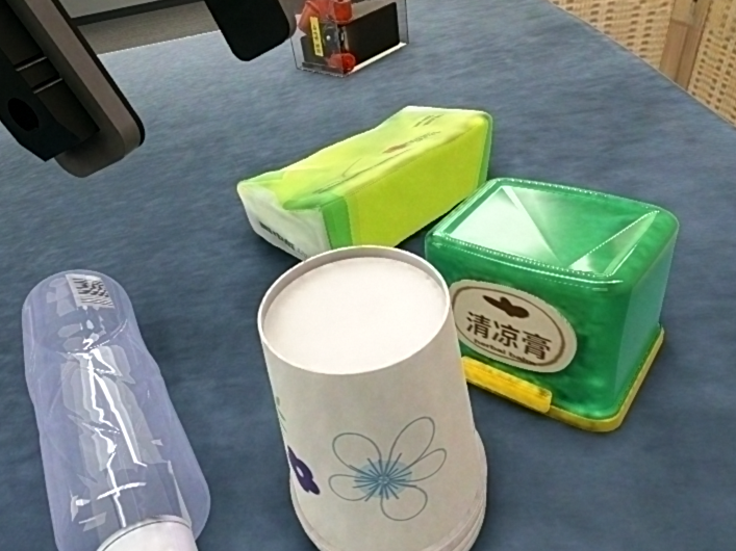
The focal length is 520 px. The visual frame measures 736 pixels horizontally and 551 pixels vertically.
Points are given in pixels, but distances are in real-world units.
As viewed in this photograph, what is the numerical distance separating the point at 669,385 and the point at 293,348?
0.580ft

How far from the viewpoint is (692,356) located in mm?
241

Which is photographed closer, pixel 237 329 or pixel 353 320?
pixel 353 320

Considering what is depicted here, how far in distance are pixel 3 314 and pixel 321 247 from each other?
8.83 inches

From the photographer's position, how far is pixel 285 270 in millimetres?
332

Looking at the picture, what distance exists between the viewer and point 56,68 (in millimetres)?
95

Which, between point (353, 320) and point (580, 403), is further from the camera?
point (580, 403)

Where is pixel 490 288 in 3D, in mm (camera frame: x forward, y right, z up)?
(209, 47, -6)

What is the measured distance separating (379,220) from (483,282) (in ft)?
0.377

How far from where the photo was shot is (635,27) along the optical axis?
3.083ft

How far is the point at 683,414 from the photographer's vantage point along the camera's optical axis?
21.8cm

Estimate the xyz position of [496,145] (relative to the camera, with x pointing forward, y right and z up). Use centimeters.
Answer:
(42.3, 9.8, 10.0)

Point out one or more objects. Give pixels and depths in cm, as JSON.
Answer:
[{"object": "translucent plastic bottle", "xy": [72, 385], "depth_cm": 20.1}, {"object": "yellow green tissue pack", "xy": [426, 182], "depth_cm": 32.4}, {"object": "clear plastic box", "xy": [341, 10], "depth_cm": 56.7}]

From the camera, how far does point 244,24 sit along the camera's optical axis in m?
0.161

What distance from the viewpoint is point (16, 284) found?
36.4 cm

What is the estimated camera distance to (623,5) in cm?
92.3

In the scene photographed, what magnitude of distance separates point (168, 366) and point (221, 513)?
99 mm

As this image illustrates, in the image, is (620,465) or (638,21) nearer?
(620,465)
